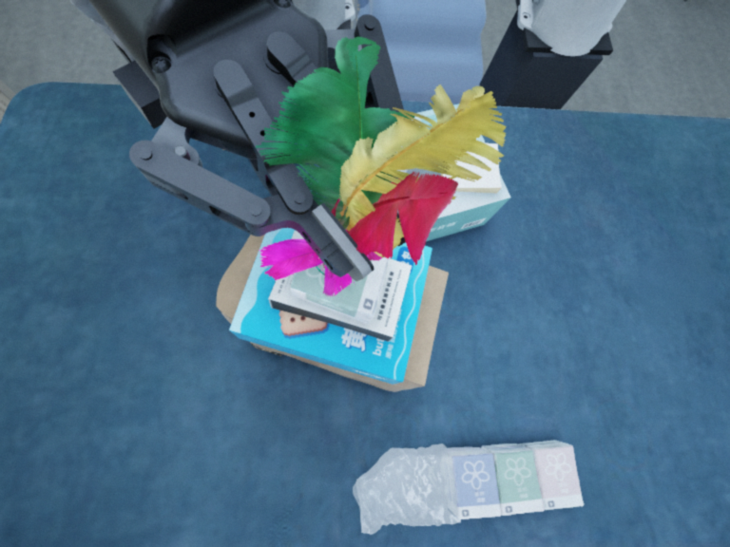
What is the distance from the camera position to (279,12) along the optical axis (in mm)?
176

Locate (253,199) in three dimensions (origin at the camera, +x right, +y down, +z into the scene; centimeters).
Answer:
(-4.7, -3.1, 16.2)

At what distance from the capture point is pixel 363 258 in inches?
6.75

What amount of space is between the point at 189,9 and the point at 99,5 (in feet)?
0.143

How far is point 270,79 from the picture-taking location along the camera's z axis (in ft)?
0.561

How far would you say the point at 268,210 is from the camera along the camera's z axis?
6.42 inches

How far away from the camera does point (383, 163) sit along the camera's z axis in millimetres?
136

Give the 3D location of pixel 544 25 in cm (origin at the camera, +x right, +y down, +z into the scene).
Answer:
(32.9, -45.6, 70.7)

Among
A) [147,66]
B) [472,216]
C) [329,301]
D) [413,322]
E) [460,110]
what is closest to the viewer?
[460,110]

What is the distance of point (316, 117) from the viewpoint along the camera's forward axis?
0.129 meters

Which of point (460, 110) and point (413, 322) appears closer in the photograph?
point (460, 110)

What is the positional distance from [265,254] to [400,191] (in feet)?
0.347

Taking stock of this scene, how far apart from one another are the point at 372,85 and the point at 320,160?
60 mm

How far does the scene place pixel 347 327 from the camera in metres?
0.340

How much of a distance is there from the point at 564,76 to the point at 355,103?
84.7 cm

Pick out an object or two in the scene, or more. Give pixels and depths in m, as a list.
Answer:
- long tissue multipack (448, 491): 0.472 m
- feathered shuttlecock (371, 134): 0.132 m

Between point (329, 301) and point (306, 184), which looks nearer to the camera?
point (306, 184)

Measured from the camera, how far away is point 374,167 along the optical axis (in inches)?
5.50
